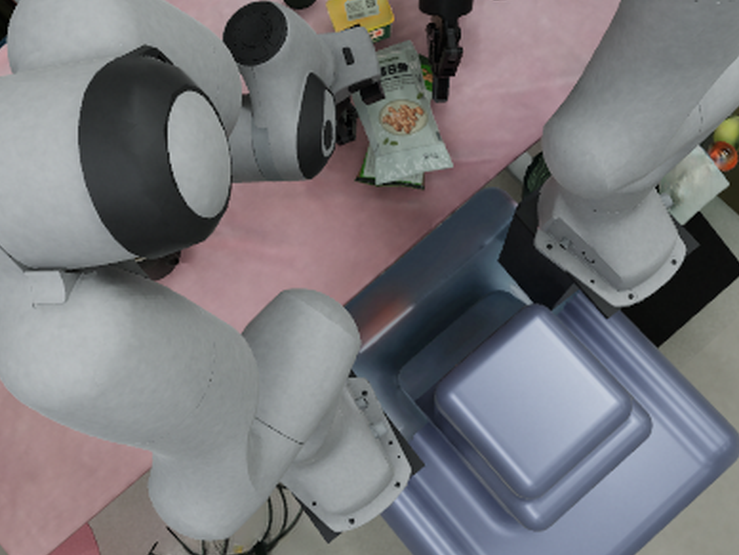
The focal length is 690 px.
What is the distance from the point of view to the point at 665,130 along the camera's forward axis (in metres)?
0.620

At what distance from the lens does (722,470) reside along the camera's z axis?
125.9 centimetres

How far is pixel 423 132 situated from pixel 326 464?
0.488 m

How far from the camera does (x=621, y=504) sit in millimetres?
1248

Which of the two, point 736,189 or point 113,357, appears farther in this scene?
point 736,189

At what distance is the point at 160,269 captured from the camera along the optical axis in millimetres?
1024

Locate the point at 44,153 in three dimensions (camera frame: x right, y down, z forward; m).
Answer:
(-0.157, -0.060, 0.339)

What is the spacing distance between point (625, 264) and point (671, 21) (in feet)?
1.454

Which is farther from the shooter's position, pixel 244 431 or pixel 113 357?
pixel 244 431

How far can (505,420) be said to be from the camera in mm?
930

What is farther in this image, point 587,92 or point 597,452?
point 597,452

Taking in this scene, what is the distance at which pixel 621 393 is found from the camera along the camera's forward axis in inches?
36.60

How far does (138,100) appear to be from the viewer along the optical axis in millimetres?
338

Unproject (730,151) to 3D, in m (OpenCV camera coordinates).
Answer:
(0.741, -0.257, 1.422)

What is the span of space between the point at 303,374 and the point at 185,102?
1.022ft

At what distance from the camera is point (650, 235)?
0.910 meters

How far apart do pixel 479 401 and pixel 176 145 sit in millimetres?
683

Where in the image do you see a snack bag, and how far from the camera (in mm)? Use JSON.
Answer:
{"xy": [400, 136], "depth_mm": 1003}
